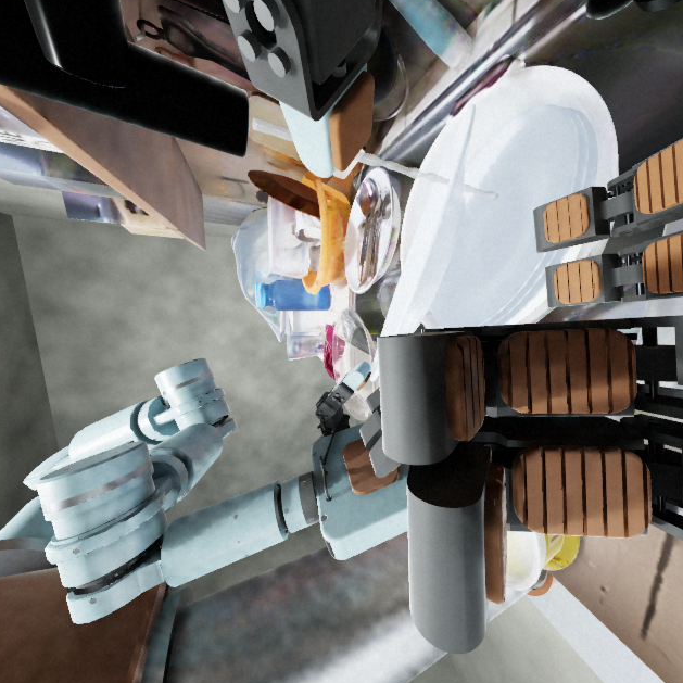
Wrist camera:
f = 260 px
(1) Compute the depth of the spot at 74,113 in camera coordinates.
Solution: 24.0 cm
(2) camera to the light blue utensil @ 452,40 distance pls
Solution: 26.5 cm
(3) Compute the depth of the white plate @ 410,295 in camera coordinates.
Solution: 14.2 cm
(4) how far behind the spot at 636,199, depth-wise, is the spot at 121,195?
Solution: 37.5 cm
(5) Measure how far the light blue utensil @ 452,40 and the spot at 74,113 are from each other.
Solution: 37.8 cm
